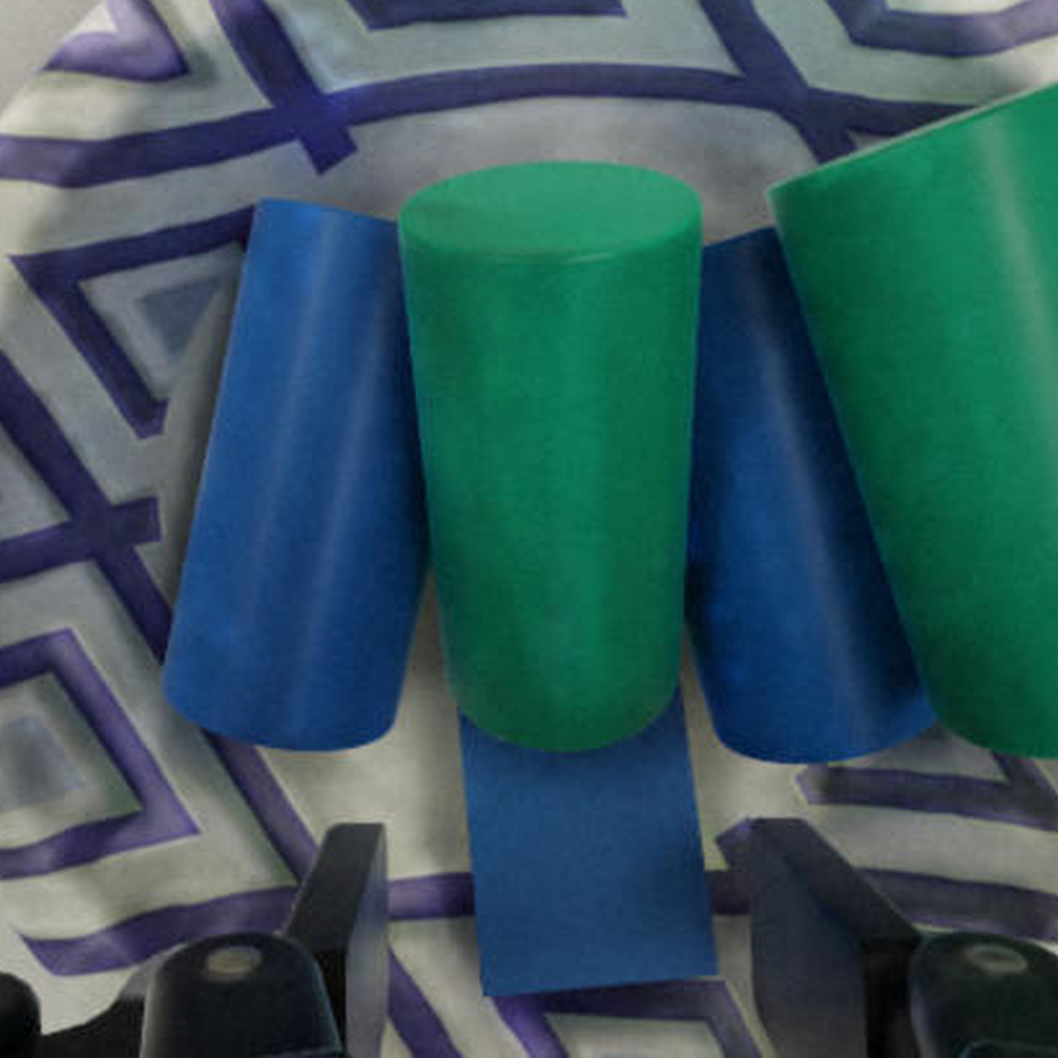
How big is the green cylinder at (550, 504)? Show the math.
True span ≈ 6.4 cm
Opposite edges: (550, 163), (550, 750)
Span in the image = 750 - 163 = 587 px
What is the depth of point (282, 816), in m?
0.136
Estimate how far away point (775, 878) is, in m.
0.108
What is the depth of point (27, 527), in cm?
11.5
